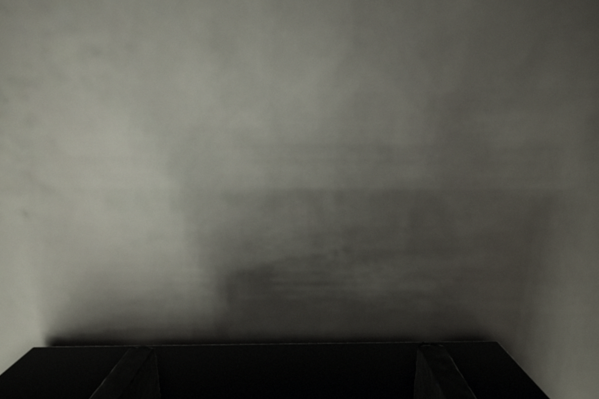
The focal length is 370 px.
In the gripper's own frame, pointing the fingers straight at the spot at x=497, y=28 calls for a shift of 75 mm to the right and 114 mm up.
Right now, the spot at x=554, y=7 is 157 mm from the gripper tips.
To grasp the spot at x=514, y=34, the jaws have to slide right.
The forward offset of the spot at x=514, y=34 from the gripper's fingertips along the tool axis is 31 mm.
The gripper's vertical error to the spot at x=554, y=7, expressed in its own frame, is 120 mm up.
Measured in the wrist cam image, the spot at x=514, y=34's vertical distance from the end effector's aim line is 112 mm up.
